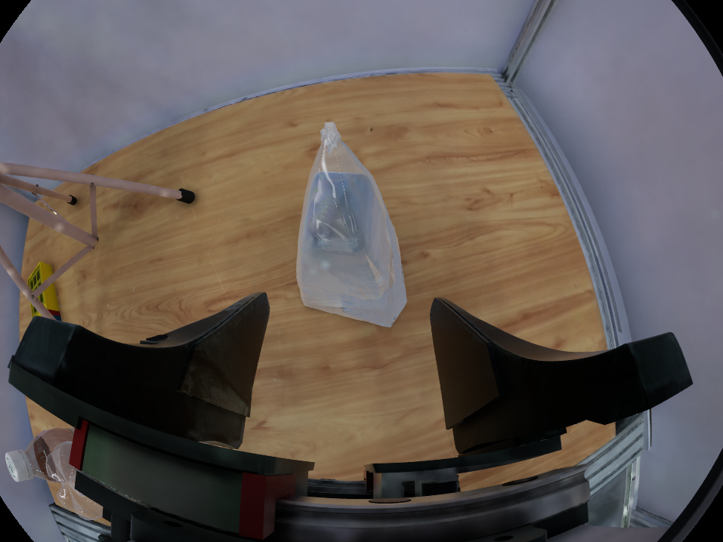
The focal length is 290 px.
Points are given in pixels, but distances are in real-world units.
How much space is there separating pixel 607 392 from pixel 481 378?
0.052 metres

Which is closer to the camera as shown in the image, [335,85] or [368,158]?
[368,158]

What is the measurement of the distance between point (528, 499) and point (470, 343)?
7.3cm

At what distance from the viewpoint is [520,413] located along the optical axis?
66 mm

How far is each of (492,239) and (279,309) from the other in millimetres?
290

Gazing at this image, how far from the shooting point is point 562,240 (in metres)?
0.371

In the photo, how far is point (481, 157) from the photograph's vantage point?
399 millimetres

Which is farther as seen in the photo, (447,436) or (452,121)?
(452,121)

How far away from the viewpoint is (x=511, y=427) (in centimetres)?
6.9

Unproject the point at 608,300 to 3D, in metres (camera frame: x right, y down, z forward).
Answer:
(0.438, 0.053, 0.386)

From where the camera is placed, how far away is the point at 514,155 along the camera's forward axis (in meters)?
0.403

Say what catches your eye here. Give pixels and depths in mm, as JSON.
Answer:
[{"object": "pink tripod stand", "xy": [122, 184], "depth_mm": 264}]

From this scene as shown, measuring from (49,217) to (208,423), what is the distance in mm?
397

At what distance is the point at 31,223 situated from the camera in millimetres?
361

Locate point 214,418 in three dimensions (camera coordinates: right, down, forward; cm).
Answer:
(-5.2, 5.3, 8.5)

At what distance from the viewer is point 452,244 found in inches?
14.31

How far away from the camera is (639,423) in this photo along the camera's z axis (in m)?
0.304

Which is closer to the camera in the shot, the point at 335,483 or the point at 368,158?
the point at 335,483
